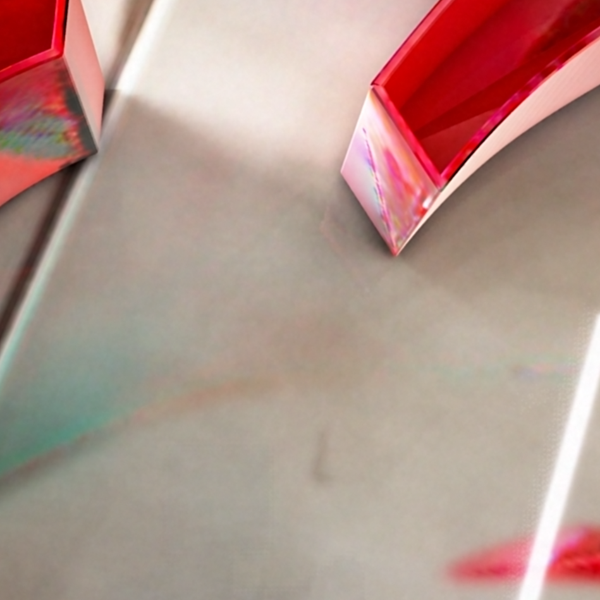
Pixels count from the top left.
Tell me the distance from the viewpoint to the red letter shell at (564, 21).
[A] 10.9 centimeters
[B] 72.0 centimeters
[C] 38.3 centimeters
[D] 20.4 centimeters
D
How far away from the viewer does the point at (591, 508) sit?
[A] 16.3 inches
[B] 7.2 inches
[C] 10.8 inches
B
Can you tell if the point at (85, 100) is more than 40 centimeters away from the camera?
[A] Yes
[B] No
B
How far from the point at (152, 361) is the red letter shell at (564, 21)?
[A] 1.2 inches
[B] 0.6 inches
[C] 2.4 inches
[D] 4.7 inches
D
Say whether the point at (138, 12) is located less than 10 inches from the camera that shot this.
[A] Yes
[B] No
A
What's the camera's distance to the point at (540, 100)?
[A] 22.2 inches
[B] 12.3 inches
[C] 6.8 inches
C
